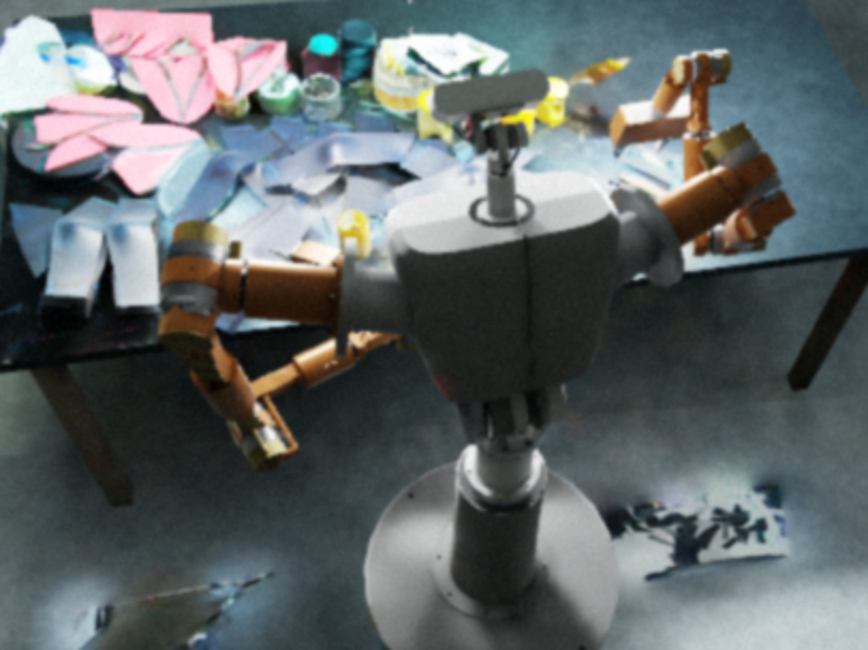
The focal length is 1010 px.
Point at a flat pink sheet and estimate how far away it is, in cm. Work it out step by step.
Pixel: (169, 39)
Edges: (94, 32), (211, 37)
Size in the image = sqrt((211 - 94)**2 + (37 - 32)**2) = 117 px
Real size ~ 26.6 cm
Depth = focal length * real size / size in the image = 1010 * 26.6 / 117 = 229.6 cm
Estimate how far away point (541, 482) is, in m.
1.82
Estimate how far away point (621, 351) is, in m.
2.91
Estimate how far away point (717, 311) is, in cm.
302.7
